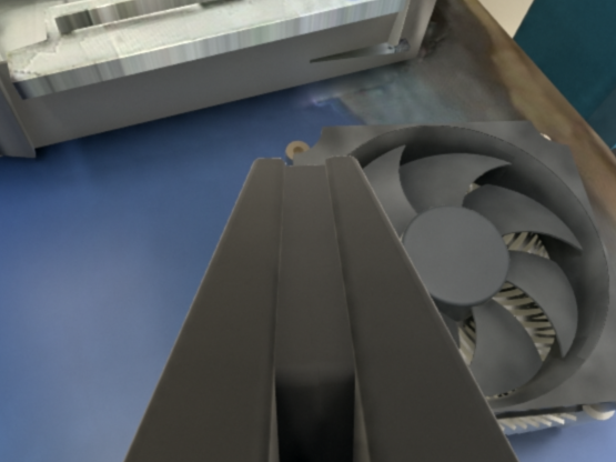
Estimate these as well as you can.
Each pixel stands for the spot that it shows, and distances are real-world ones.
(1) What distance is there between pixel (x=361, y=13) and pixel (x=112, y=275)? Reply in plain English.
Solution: From pixel (x=361, y=13) to pixel (x=112, y=275) it is 11.7 cm.
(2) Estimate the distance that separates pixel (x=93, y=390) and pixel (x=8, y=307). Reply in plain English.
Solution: distance from pixel (x=93, y=390) to pixel (x=8, y=307) is roughly 3.9 cm
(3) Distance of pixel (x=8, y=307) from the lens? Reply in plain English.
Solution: Along the camera's viewing axis, pixel (x=8, y=307) is 16.5 cm out.
